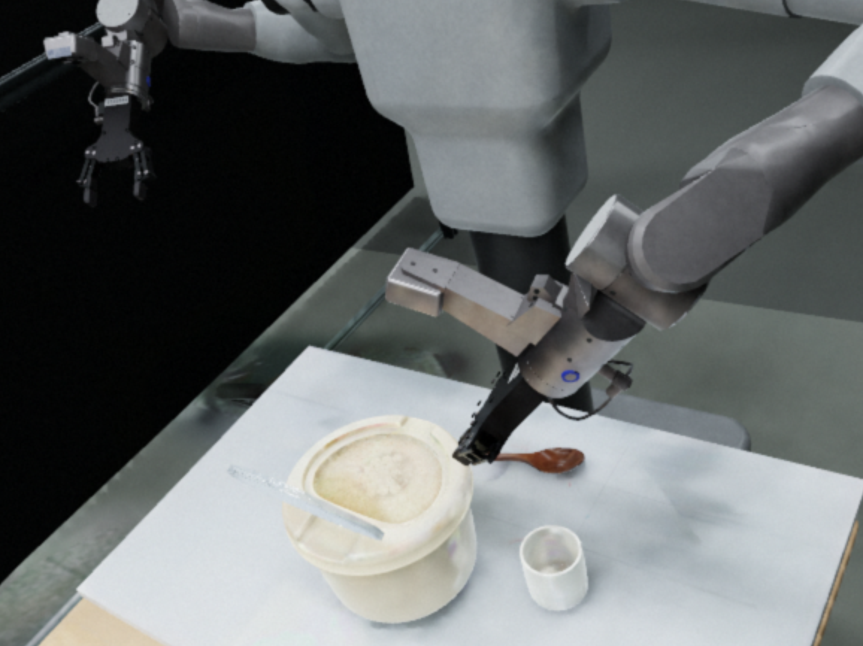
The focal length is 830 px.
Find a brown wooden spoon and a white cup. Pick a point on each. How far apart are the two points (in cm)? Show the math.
Brown wooden spoon: pixel (562, 463), depth ≈ 100.7 cm
White cup: pixel (554, 567), depth ≈ 89.6 cm
Offset in the image plane ≈ 10.7 cm
Depth offset = 100.7 − 89.6 = 11.1 cm
Total distance = √(offset in the image plane² + depth offset²) = √(10.7² + 11.1²) = 15.4 cm
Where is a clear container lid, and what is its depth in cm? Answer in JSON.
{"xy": [321, 519], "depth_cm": 84.4}
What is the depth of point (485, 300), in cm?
62.8
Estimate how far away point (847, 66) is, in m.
0.551
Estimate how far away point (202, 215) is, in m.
2.264
